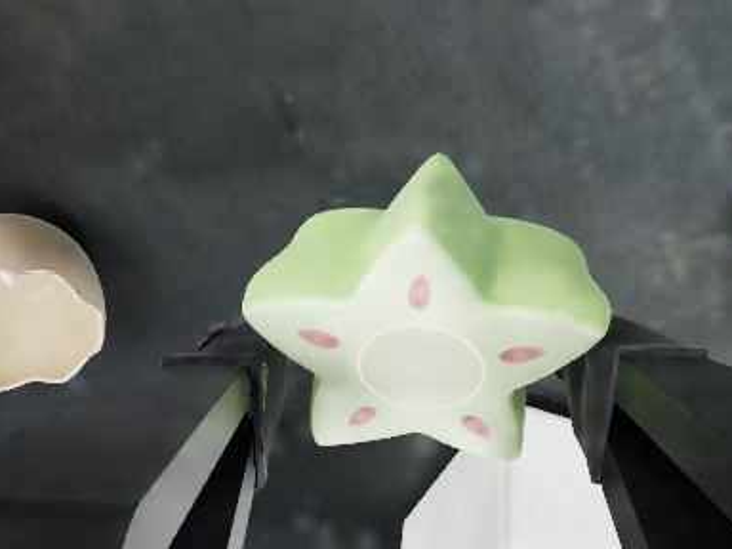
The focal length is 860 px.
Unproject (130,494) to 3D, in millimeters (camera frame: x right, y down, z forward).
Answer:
(-21, 20, 78)

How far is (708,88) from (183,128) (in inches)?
4.14

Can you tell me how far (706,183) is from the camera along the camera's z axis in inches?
7.03

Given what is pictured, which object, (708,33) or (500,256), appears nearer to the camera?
(500,256)

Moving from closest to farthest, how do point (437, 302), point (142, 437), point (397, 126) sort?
point (142, 437), point (437, 302), point (397, 126)

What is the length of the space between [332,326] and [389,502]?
0.17m

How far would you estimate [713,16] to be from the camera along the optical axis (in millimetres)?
153

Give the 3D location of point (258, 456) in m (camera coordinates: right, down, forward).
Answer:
(-0.016, 0.027, 0.128)

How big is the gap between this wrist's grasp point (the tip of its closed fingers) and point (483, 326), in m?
0.03

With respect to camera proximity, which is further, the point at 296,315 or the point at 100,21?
the point at 100,21

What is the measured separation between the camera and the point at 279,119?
178 millimetres

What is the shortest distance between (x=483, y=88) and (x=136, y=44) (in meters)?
0.07

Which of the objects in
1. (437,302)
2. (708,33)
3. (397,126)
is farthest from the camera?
(397,126)

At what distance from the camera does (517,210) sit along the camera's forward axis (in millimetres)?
188

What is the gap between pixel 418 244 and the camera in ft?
0.35

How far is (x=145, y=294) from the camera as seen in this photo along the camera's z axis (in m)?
0.22

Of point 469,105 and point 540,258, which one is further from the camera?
point 469,105

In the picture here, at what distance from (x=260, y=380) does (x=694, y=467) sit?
0.06 metres

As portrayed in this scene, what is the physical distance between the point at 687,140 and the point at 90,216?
133mm

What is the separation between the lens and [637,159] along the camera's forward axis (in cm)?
17.6

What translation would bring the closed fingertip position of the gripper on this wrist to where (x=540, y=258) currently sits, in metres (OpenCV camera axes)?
(0.016, -0.010, -0.026)

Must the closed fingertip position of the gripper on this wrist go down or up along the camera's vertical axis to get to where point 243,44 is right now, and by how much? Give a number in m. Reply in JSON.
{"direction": "up", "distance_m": 0.052}

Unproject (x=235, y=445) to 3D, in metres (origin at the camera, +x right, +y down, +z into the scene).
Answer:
(-0.019, 0.025, 0.127)

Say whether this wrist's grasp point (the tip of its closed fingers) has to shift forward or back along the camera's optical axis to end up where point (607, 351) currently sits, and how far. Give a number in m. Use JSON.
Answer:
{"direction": "back", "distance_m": 0.028}

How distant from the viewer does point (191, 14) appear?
163 mm

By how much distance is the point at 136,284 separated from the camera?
21.7 cm

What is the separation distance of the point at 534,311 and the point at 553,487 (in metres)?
0.11
